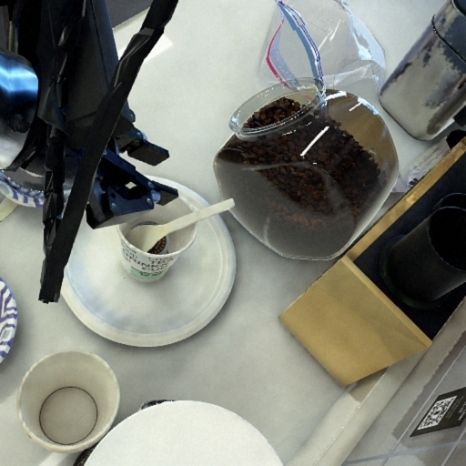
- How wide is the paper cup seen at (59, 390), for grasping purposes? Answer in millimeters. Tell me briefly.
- Roughly 89mm.
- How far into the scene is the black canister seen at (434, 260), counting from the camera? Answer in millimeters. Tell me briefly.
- I'd say 533mm.
